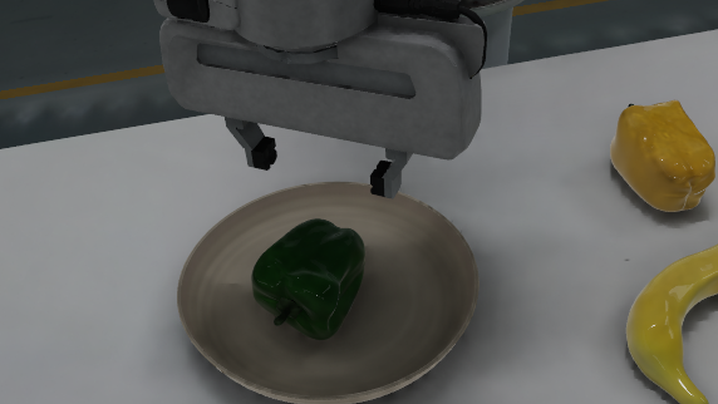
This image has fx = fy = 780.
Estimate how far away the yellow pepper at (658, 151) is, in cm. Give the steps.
Actual size ≈ 9.6 cm
Endpoints: (627, 106), (696, 205)
Size in the image = sqrt((696 - 627)^2 + (205 - 106)^2) = 121 px
Distance from the camera = focal length * actual size / size in the image = 780 * 9.6 / 121 = 61.9 cm
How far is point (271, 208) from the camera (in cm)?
67.4
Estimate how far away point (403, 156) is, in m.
0.474
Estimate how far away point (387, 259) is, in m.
0.630
